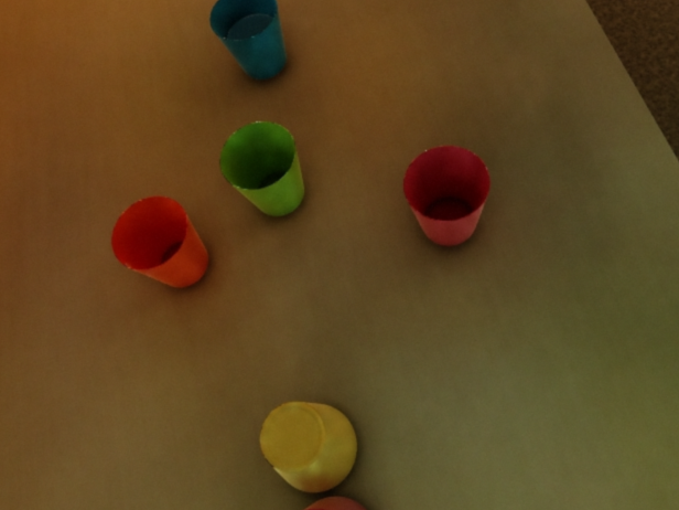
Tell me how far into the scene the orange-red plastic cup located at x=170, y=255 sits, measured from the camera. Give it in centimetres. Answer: About 68.1 centimeters from the camera.
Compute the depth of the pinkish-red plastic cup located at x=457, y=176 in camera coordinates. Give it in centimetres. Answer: Maybe 61.2 centimeters.
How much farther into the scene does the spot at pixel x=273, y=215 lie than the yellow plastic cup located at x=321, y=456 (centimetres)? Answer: Around 17.5 centimeters, I think.
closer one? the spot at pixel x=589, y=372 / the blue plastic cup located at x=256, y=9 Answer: The spot at pixel x=589, y=372, by the look of it.
